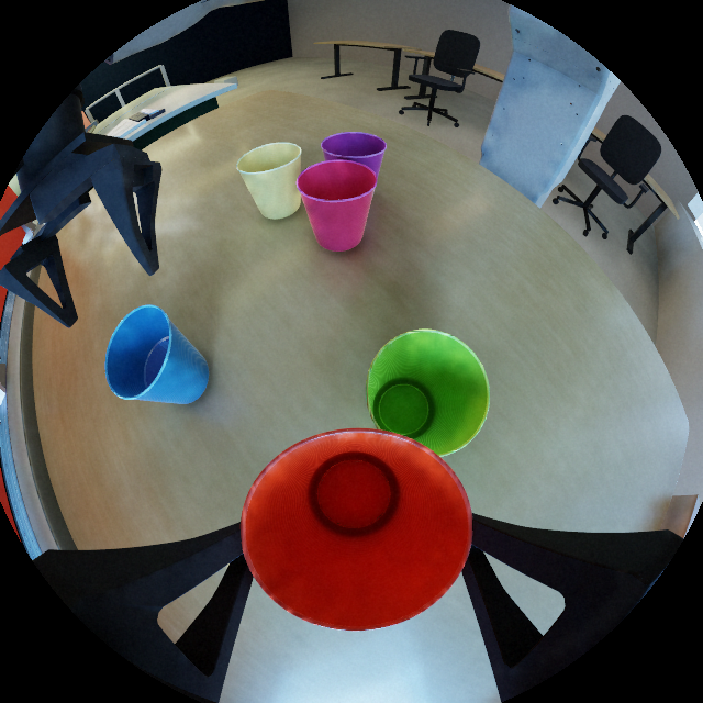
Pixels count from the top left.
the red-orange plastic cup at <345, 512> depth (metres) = 0.137
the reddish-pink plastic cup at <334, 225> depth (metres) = 0.230
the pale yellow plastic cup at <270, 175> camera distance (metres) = 0.223
